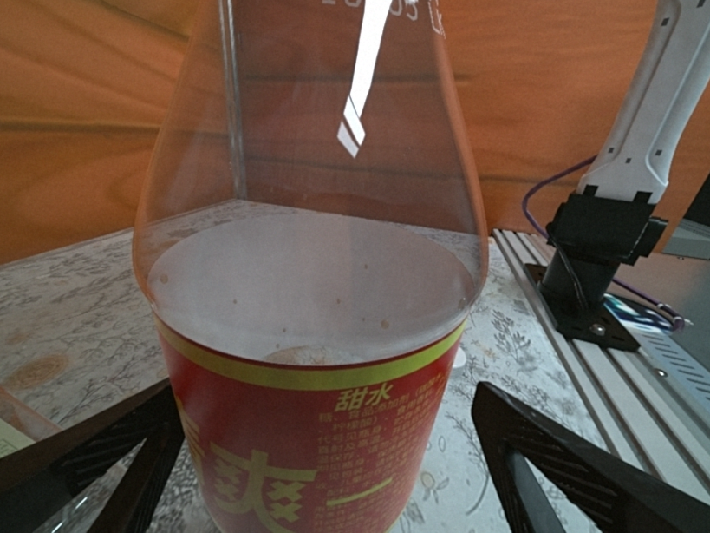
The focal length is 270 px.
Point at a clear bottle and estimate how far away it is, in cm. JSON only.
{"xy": [296, 231], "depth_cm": 3.0}
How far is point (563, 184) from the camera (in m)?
0.57
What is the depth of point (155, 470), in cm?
7.0
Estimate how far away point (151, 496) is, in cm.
6.9
